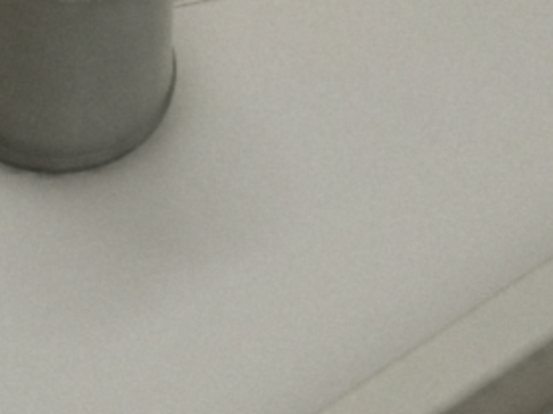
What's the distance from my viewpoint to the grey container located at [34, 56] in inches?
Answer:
22.6 inches
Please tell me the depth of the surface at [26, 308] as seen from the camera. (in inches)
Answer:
23.0 inches
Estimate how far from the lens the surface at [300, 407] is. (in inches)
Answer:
22.8 inches
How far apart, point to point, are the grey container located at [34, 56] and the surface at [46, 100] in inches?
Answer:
0.5 inches
